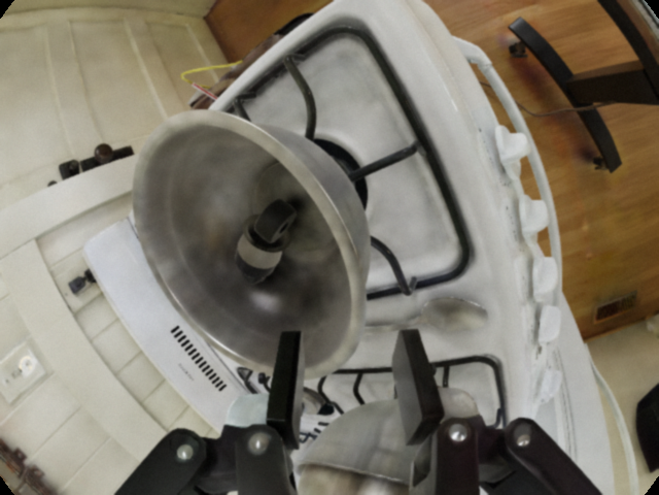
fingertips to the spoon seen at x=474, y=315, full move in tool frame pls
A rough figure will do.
Measured from the fingertips in the tool frame, the spoon seen at x=474, y=315 lies 0.12 m to the right, 0.07 m down and 0.09 m forward.
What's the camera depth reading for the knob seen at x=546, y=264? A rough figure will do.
The z-distance from the camera to the knob seen at x=546, y=264 is 0.23 m.
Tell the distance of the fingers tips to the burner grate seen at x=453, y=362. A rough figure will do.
Measured at the fingertips, my distance to the burner grate seen at x=453, y=362 is 0.22 m.
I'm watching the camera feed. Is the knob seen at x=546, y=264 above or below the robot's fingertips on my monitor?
In the picture, the knob seen at x=546, y=264 is above the robot's fingertips.
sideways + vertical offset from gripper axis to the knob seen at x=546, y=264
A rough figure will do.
The in-plane displacement from the gripper axis to the knob seen at x=546, y=264 amounts to 0.22 m to the right and 0.05 m down.
